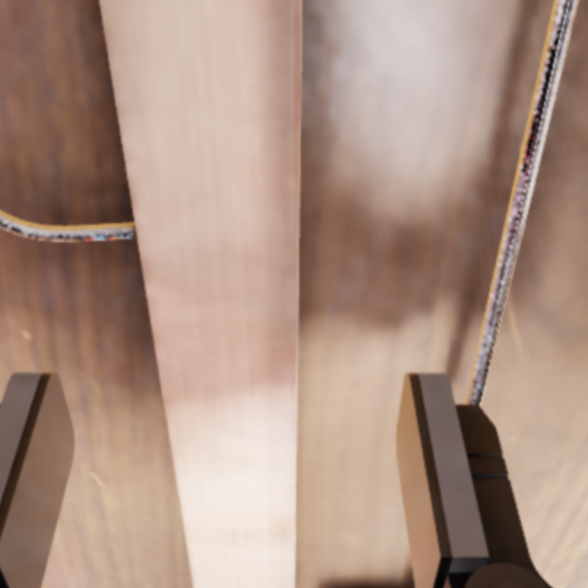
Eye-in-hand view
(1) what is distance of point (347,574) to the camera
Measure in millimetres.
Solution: It's about 233 mm away.
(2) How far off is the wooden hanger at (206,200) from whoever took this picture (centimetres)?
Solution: It's 13.1 cm away.
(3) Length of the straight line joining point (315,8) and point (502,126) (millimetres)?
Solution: I get 38 mm.
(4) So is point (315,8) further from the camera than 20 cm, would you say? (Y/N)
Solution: N
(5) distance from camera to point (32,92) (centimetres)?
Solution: Close to 13.2 cm.
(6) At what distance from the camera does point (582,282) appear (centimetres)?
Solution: Estimated at 16.1 cm.
